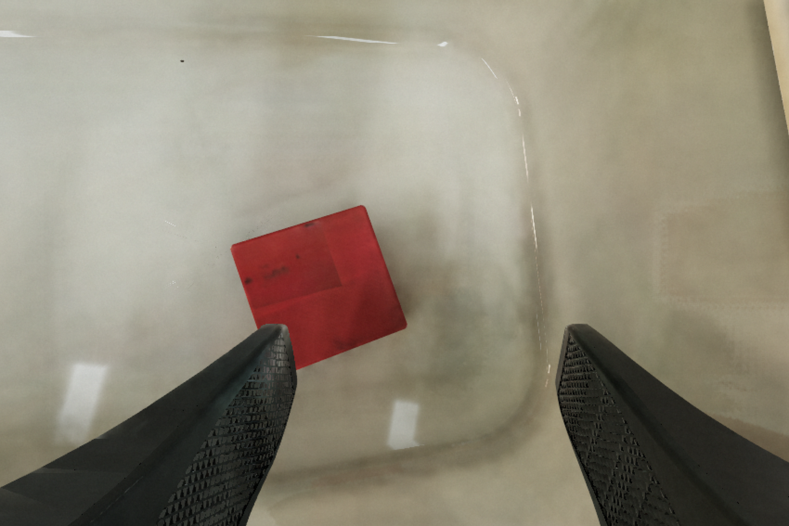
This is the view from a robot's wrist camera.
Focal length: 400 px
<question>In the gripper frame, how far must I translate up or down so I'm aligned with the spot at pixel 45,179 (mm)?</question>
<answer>23 mm up</answer>
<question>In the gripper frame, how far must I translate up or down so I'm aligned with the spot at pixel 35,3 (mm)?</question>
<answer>91 mm up</answer>
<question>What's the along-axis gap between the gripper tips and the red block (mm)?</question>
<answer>37 mm</answer>
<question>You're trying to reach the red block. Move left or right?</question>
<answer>left</answer>
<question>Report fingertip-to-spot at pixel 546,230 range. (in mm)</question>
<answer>121 mm</answer>
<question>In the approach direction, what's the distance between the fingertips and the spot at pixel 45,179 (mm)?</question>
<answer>90 mm</answer>
